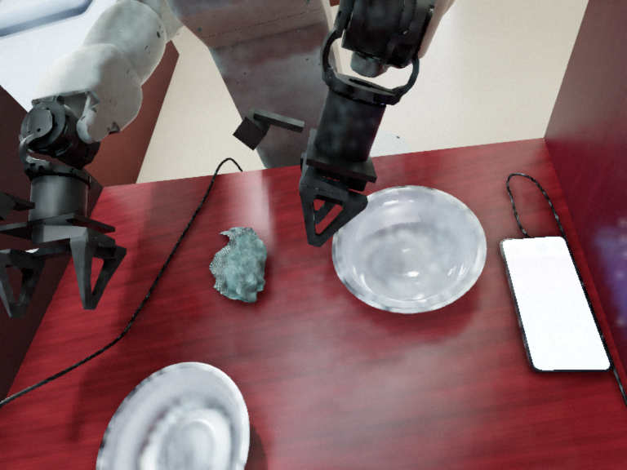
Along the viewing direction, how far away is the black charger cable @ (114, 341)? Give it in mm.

511 millimetres.

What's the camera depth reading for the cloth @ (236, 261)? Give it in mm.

Estimated at 568 millimetres.

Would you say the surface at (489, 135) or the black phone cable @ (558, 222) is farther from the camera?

I think the surface at (489, 135).

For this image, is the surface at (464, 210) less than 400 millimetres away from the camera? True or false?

false

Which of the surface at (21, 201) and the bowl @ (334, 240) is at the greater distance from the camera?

The bowl @ (334, 240).

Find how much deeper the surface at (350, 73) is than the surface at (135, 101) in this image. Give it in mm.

The surface at (350, 73) is 1510 millimetres farther back.

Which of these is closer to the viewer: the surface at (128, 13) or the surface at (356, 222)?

The surface at (356, 222) is closest.

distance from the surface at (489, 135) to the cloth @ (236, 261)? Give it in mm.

My estimate is 1417 millimetres.

